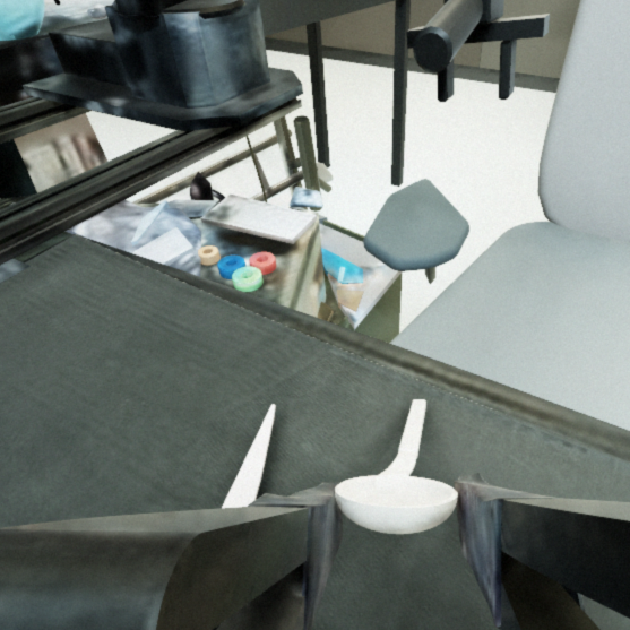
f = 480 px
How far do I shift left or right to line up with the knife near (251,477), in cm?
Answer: 5.0 cm to the left.
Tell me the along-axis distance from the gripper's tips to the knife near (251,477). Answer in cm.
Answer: Approx. 5.2 cm.
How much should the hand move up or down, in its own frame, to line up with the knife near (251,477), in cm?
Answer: 1.6 cm down.
